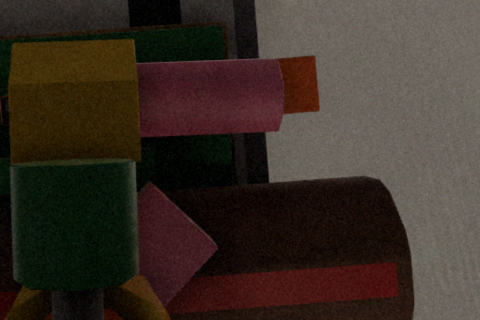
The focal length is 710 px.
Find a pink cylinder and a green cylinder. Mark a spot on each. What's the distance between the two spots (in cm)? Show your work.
Pink cylinder: pixel (255, 93), depth ≈ 15.1 cm
Green cylinder: pixel (89, 255), depth ≈ 9.0 cm
Difference in the image plane ≈ 3.8 cm
Depth difference = 15.1 - 9.0 = 6.1 cm
Straight-line distance = sqrt(difference in the image plane^2 + depth difference^2) = sqrt(3.8^2 + 6.1^2) = 7.2 cm
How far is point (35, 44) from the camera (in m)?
0.127
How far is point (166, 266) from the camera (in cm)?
15.3
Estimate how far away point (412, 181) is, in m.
0.302
